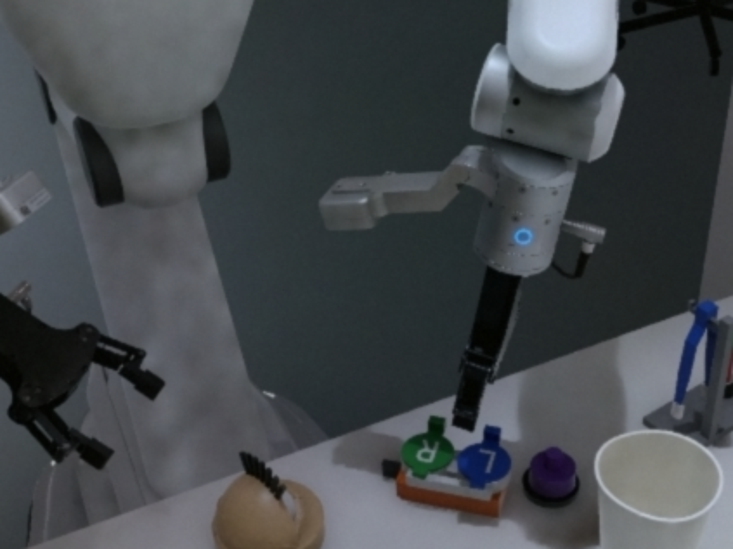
How far away does the eye @ (286, 518) sit from the point where this was shot?
(A) 208 mm
(B) 405 mm
(C) 787 mm
(D) 1530 mm
(C) 787 mm
How far does the lidded container @ (491, 473) lie from the point of view of this shot?
(A) 379 mm
(B) 826 mm
(B) 826 mm
For this image, is the camera closer to point (120, 426) or not, when compared with the white container @ (654, 489)?
(A) No
(B) Yes
(A) No
Order point (343, 205) and point (286, 463) by distance to the camera: which is closest?
(A) point (343, 205)
(B) point (286, 463)
(A) point (343, 205)
Estimate depth: point (26, 369).
(A) 739 mm
(B) 2114 mm
(C) 1250 mm
(A) 739 mm
I want the depth gap: how far behind the orange rectangular block @ (465, 504) is point (241, 390)?
(A) 6783 mm
(B) 666 mm
(C) 3129 mm
(D) 1443 mm
(B) 666 mm
How far does the camera sit from point (499, 186)?
(A) 1210 mm
(B) 685 mm
(C) 3775 mm
(D) 2137 mm
(B) 685 mm
How far from the camera would you say point (75, 385) is?
(A) 445 mm
(B) 753 mm
(B) 753 mm
